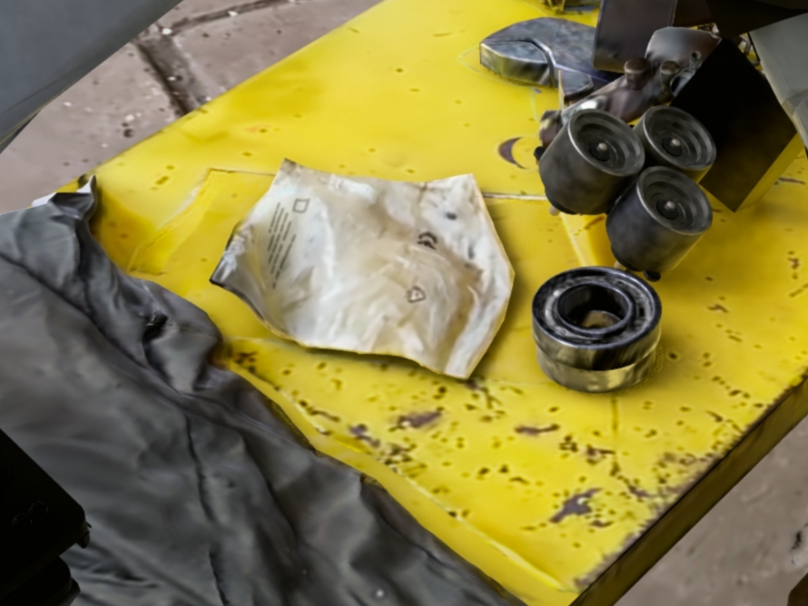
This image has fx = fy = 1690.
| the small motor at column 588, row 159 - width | 2 in. |
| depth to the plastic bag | 29 in. |
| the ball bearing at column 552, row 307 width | 2 in. |
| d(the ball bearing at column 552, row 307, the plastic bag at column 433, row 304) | 2 in. |
